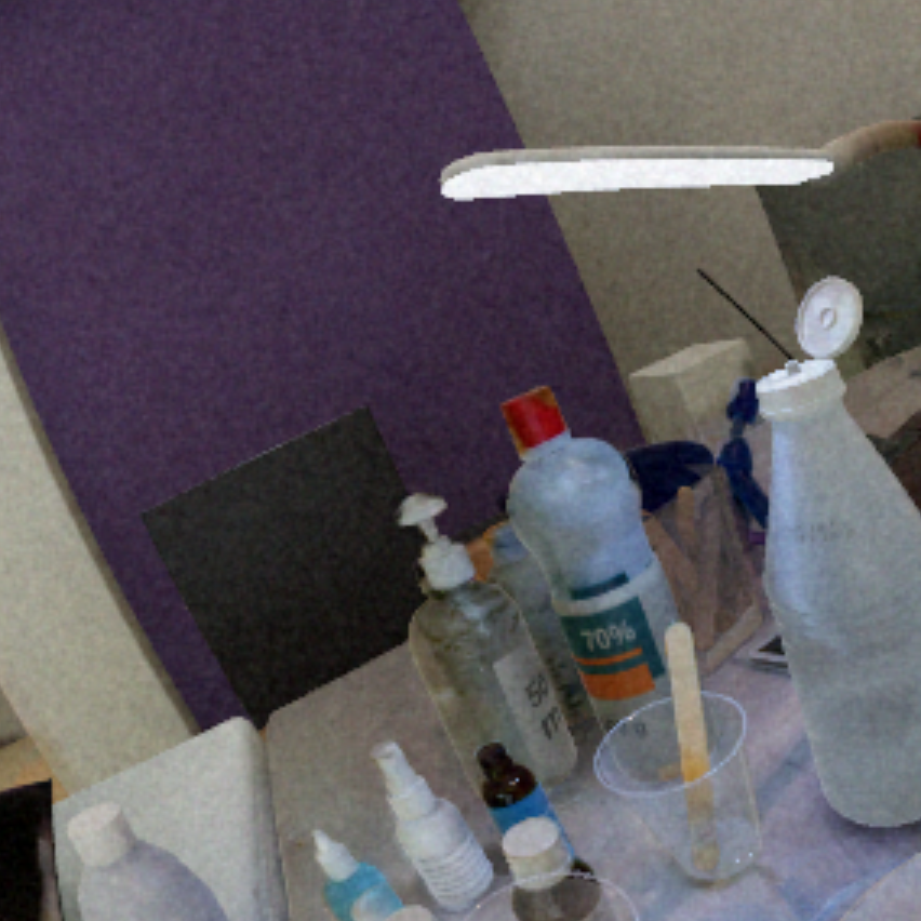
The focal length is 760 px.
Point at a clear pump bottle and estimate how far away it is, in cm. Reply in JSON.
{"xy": [458, 640], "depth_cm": 45.8}
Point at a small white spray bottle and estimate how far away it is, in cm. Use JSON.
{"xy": [449, 873], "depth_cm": 37.8}
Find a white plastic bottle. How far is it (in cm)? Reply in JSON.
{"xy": [831, 530], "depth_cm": 27.3}
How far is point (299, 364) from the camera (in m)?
1.880
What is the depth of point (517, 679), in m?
0.467
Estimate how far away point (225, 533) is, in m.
1.277
